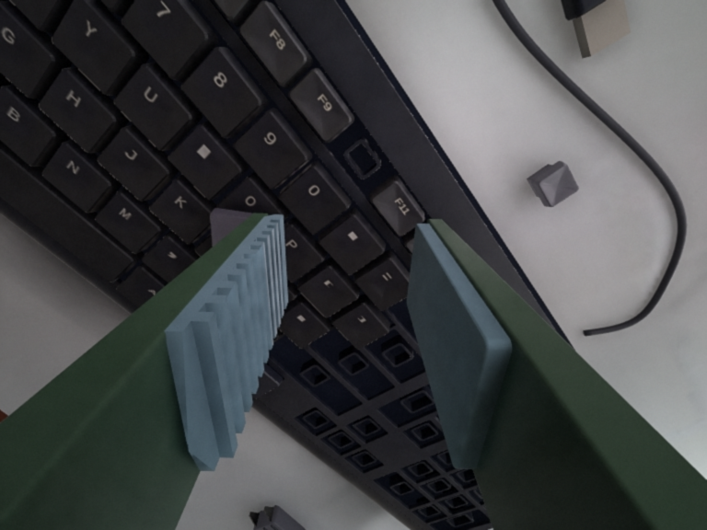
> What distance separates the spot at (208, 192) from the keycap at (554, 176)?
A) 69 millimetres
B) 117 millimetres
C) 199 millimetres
B) 117 millimetres
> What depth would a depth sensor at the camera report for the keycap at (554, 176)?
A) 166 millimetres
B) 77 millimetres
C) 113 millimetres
C) 113 millimetres
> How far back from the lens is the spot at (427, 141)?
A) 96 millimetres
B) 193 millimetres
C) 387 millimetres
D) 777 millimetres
A) 96 millimetres
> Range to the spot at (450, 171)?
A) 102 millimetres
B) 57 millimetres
A) 102 millimetres
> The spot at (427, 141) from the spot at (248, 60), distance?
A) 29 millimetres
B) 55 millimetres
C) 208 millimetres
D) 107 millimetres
B) 55 millimetres
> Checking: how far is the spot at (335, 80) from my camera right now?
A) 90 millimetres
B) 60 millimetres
A) 90 millimetres
